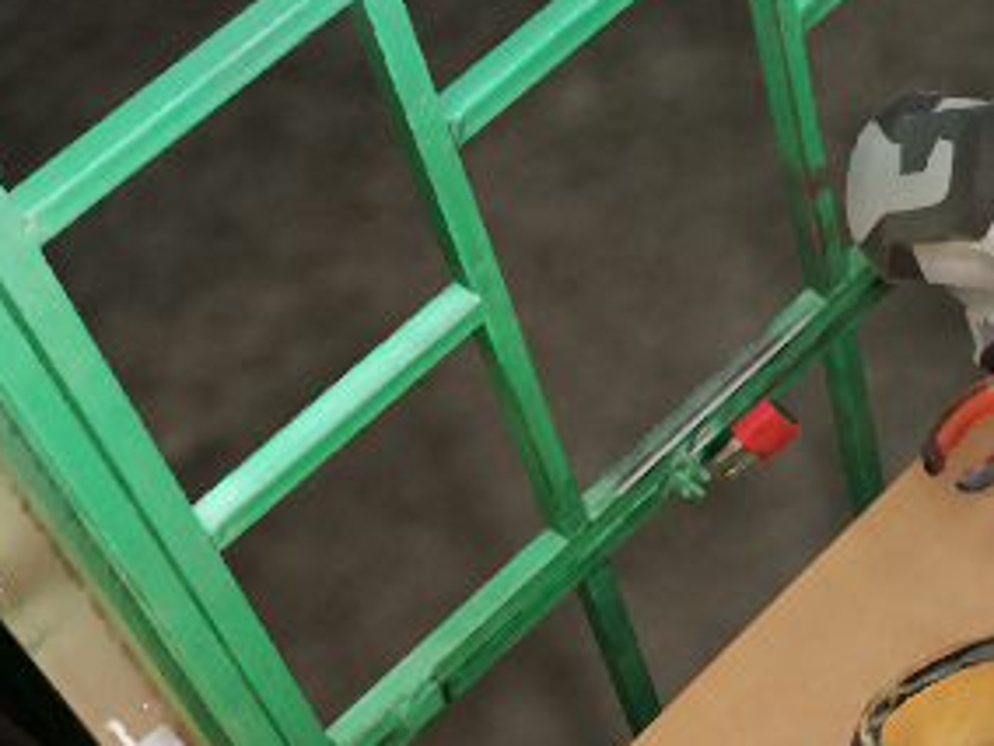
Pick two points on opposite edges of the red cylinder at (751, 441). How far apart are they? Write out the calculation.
True size ≈ 6.3 cm
Edges: (713, 476), (788, 409)
Size in the image = √((788 - 713)² + (476 - 409)²) = 101 px
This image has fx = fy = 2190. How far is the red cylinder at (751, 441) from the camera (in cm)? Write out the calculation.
Distance from the camera = focal length · true size / size in the image = 2190 · 6.3 / 101 = 136.6 cm
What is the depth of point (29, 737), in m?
2.405
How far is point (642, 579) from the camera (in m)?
2.364
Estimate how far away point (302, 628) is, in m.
2.418
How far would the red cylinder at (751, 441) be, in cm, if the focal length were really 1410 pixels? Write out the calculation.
Distance from the camera = focal length · true size / size in the image = 1410 · 6.3 / 101 = 88.0 cm
